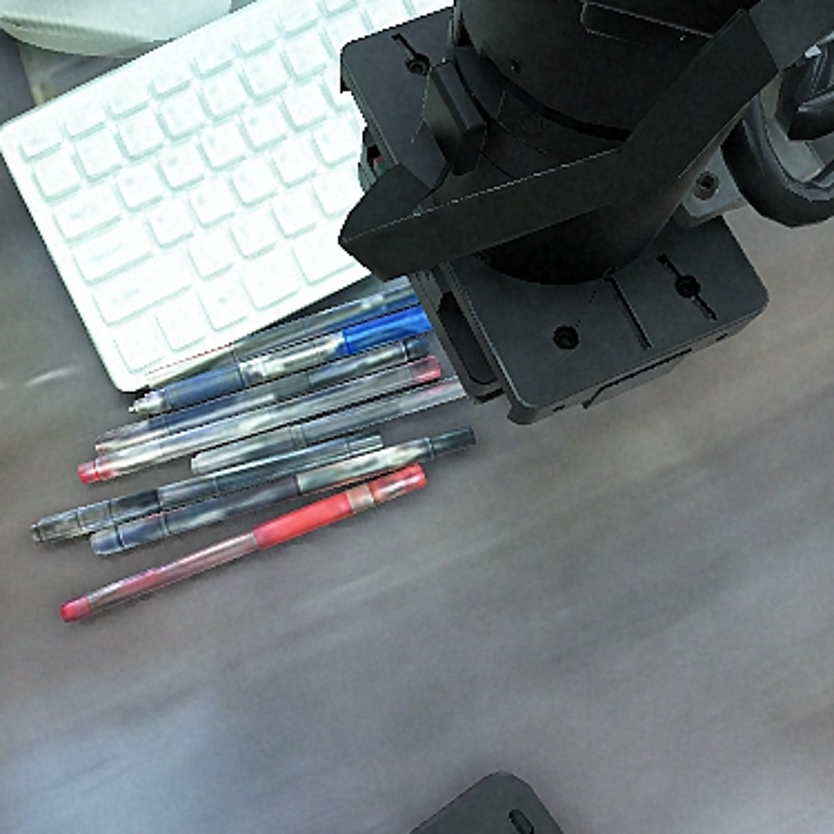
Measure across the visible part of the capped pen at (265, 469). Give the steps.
Physical size ≈ 9.9 cm
Opposite edges: (136, 506), (380, 437)
Apparent size = sqrt((380 - 136)^2 + (506 - 437)^2) = 254 px
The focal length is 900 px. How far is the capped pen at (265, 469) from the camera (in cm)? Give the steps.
Depth = focal length * physical size / apparent size = 900 * 9.9 / 254 = 35.1 cm
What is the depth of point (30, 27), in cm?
39.2
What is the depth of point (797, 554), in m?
0.35
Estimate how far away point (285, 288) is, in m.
0.37
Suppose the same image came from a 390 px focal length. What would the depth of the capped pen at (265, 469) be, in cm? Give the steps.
Depth = focal length * physical size / apparent size = 390 * 9.9 / 254 = 15.2 cm
